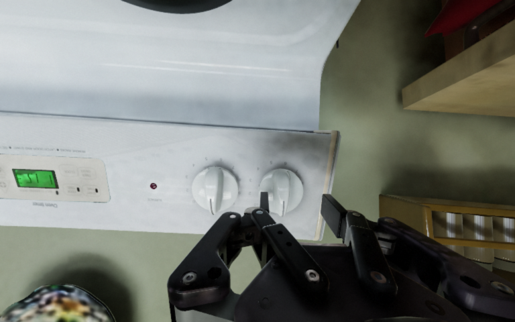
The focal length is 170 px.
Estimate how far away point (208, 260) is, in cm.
7.6
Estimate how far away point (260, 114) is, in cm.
23.7
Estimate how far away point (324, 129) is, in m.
0.37
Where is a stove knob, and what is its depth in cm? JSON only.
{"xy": [281, 202], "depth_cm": 16.5}
